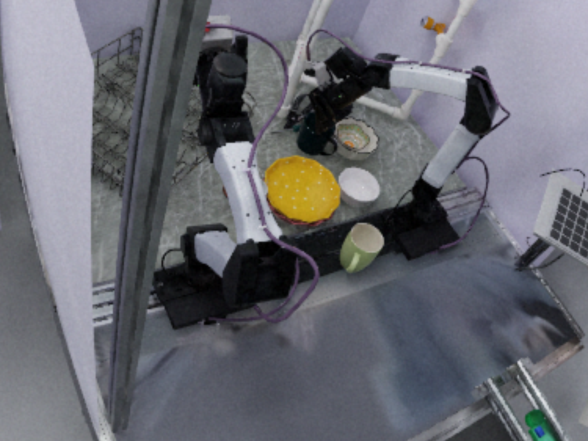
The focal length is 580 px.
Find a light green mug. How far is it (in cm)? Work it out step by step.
Location: (366, 242)
Edges: (341, 264), (376, 229)
Span in pixels = sqrt((376 - 341)^2 + (264 - 229)^2) = 49 px
Actual span ≈ 11.4 cm
Distance from the camera = focal length * actual span / span in pixels = 580 * 11.4 / 49 = 134.9 cm
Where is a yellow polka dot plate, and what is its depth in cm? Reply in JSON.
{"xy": [287, 181], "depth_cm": 144.2}
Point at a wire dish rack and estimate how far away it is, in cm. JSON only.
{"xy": [113, 179], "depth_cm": 132.1}
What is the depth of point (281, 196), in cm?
140.8
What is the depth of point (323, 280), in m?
1.30
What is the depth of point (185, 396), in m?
1.04
